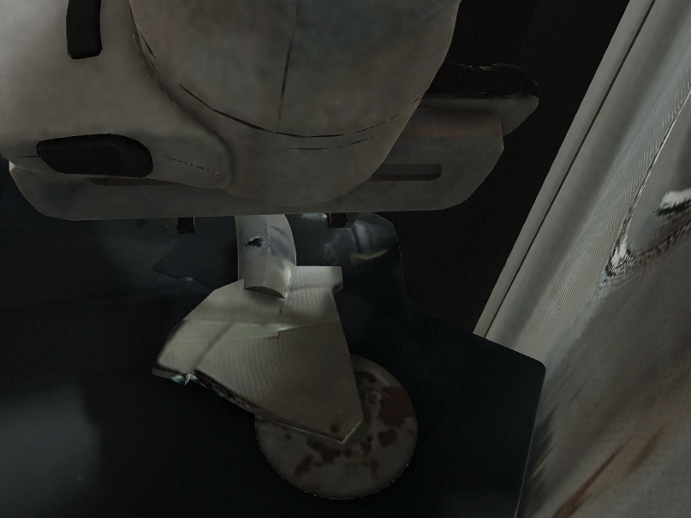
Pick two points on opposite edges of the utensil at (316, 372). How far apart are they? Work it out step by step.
True size ≈ 12.7 cm
Edges: (214, 290), (414, 451)
Size in pixels = √((414 − 214)² + (451 − 290)²) = 257 px
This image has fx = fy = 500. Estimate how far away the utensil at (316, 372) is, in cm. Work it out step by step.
Distance from the camera = focal length × true size ÷ size in pixels = 500 × 12.7 ÷ 257 = 24.7 cm
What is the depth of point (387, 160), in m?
0.20
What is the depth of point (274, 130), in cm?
12.5
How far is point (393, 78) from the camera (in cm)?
11.9
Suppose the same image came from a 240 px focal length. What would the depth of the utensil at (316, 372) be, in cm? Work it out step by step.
Distance from the camera = focal length × true size ÷ size in pixels = 240 × 12.7 ÷ 257 = 11.9 cm
